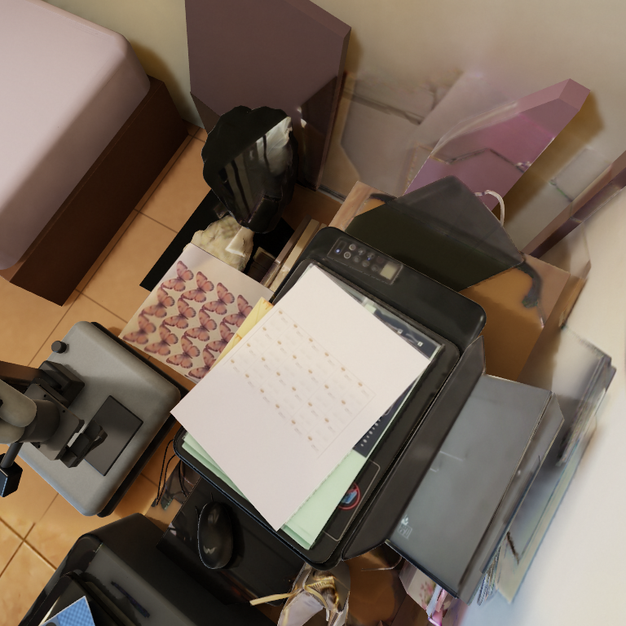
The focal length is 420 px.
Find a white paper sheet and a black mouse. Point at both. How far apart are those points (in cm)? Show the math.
White paper sheet: pixel (294, 427), depth ~ 56.1 cm
Black mouse: pixel (214, 557), depth ~ 59.5 cm
Offset in the image plane ~ 22.3 cm
Depth offset = 59.5 - 56.1 = 3.4 cm
Straight-line distance = sqrt(offset in the image plane**2 + depth offset**2) = sqrt(22.3**2 + 3.4**2) = 22.6 cm
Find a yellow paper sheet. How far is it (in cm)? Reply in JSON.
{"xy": [264, 305], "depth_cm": 62.1}
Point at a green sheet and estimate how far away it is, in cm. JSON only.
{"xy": [325, 503], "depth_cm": 53.4}
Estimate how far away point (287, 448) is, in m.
0.555
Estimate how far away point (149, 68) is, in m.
1.649
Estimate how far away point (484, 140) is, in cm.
97.0
